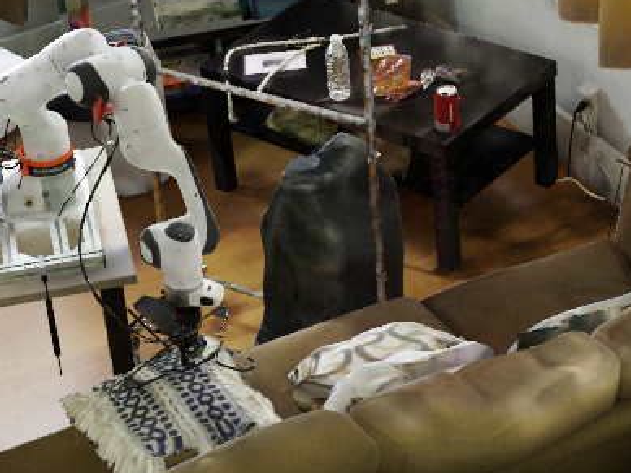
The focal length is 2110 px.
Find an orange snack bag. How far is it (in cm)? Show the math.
Location: (399, 67)
Edges: (397, 55), (397, 100)
Apparent size = 100 − 55 = 45 px
Physical size ≈ 13.0 cm
Distance = focal length × physical size / apparent size = 2110 × 13.0 / 45 = 609.6 cm
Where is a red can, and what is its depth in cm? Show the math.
Location: (446, 114)
Edges: (445, 84), (448, 133)
Apparent size = √((448 − 445)² + (133 − 84)²) = 49 px
Physical size ≈ 13.5 cm
Distance = focal length × physical size / apparent size = 2110 × 13.5 / 49 = 581.3 cm
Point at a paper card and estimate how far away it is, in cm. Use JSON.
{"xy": [256, 64], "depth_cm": 632.9}
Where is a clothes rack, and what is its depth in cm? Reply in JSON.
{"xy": [361, 8], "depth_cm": 500.1}
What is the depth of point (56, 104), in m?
6.400
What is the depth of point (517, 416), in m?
4.246
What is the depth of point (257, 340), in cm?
538.7
